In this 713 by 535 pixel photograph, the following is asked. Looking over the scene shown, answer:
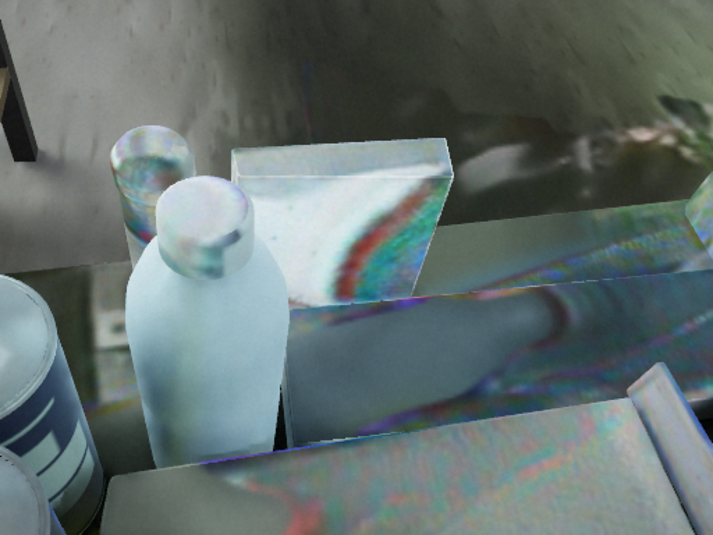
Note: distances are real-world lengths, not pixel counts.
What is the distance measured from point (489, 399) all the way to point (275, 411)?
127 millimetres

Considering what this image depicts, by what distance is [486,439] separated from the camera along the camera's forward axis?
12.38 inches

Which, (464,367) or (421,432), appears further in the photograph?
(464,367)

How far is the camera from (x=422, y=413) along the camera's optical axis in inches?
14.56

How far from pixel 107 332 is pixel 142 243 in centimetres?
8.6

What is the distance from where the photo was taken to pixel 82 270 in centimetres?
43.2

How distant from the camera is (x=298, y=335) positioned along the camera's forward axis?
1.276 feet

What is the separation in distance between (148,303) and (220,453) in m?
0.10

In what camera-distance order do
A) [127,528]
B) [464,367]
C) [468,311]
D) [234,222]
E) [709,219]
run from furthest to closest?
[709,219], [468,311], [464,367], [127,528], [234,222]

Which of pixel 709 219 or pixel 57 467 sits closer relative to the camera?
pixel 57 467

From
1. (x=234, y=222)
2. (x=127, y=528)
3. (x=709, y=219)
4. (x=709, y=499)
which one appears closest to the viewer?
(x=234, y=222)

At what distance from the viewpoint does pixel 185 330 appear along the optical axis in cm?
23.9

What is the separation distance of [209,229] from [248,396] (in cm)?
8.5

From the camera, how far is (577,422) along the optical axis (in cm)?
32.7

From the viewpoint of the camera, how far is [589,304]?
1.426ft

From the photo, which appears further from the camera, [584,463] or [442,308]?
[442,308]

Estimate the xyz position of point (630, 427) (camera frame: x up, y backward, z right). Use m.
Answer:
(-0.077, -0.330, 0.132)

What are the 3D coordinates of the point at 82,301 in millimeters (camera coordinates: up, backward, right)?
(-21, -418, -168)

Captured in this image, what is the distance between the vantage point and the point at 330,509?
28.4 cm

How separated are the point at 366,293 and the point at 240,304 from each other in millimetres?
186

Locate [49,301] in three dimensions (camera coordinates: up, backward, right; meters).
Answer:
(-0.021, -0.414, -0.187)

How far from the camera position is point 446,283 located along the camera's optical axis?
18.45 inches

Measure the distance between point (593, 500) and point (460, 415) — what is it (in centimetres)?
8.7
